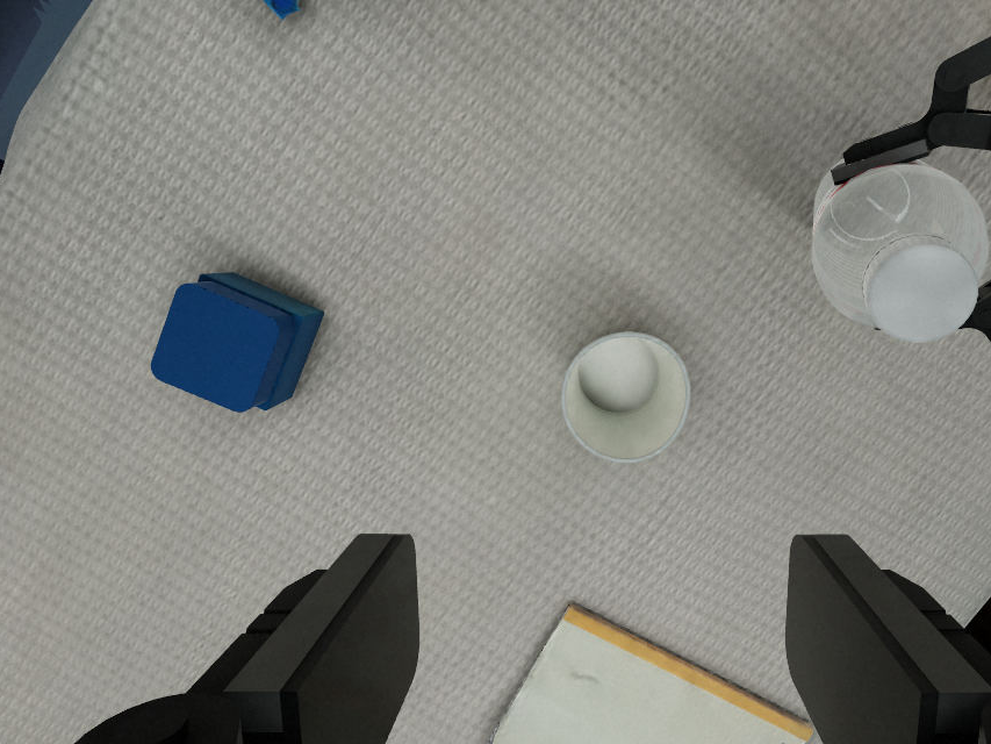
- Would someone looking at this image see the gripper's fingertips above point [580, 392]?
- Nope.
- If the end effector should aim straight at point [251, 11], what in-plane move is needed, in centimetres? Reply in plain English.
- Shift 20.4 cm to the left and 19.0 cm up.
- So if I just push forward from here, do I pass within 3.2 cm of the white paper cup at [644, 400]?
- Nope.
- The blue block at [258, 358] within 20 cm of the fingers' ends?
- Nope.
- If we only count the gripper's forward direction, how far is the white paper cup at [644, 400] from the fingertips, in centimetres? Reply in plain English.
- 34.1 cm ahead.
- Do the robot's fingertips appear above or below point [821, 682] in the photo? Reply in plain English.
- The robot's fingertips appear above point [821, 682] in the photo.
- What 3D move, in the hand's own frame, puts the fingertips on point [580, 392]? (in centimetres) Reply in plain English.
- Using the gripper's own axes, the move from the fingertips to point [580, 392] is 0.9 cm to the left, 3.9 cm down and 33.0 cm forward.
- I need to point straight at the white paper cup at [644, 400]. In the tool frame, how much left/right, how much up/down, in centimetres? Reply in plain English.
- In the tool frame, pointing the fingers straight at the white paper cup at [644, 400] calls for a shift of 3.2 cm to the right and 4.6 cm down.
